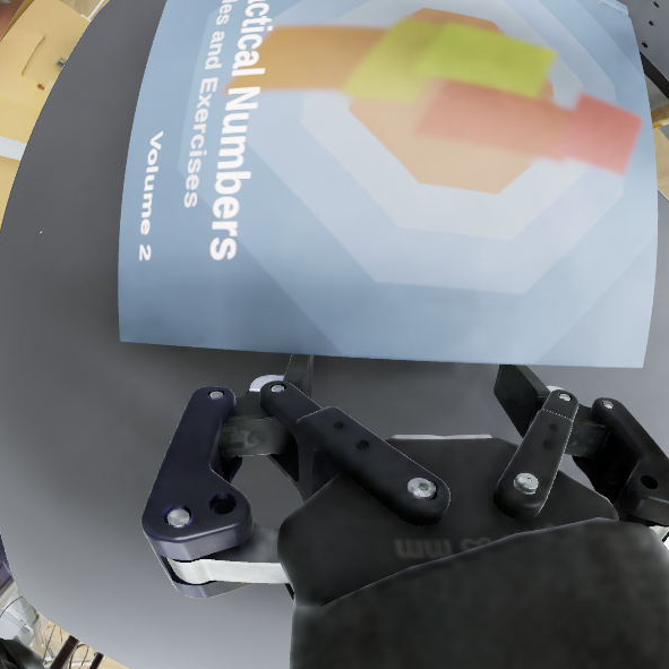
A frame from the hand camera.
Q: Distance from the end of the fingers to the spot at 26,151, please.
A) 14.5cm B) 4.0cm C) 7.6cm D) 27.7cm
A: D)
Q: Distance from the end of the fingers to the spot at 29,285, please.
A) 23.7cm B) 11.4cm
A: A)
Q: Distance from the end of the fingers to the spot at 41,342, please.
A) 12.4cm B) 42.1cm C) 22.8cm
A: C)
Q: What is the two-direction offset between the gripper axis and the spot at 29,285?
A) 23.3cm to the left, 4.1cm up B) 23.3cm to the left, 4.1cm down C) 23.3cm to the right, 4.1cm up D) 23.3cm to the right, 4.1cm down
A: A)
